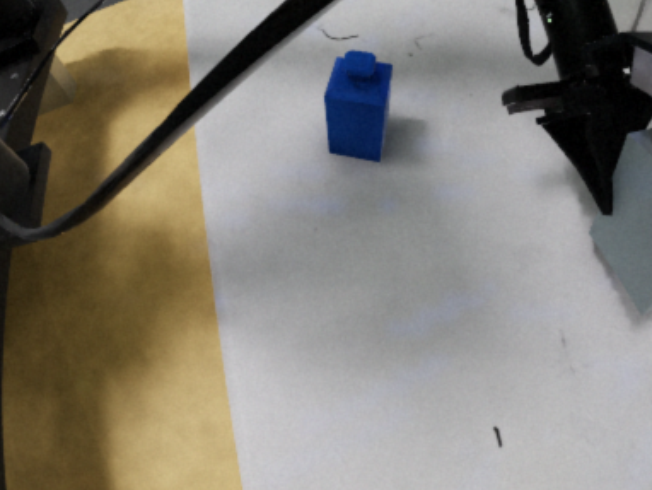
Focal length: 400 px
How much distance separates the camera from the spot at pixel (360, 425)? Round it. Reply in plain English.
Seen from the camera, the spot at pixel (360, 425) lies at a depth of 0.26 m.
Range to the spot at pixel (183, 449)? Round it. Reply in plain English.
The distance from the camera to the spot at pixel (183, 449) is 0.27 m.
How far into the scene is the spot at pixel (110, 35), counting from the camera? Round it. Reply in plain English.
Judging by eye, the spot at pixel (110, 35) is 0.48 m from the camera.
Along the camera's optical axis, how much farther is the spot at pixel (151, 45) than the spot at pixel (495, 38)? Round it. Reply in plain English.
The spot at pixel (151, 45) sits deeper in the scene than the spot at pixel (495, 38), by 0.07 m.
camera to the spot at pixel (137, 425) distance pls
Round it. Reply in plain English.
The camera sees the spot at pixel (137, 425) at a depth of 0.28 m.
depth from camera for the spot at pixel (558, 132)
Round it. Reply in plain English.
From the viewpoint of this photo, the spot at pixel (558, 132) is 0.26 m away.
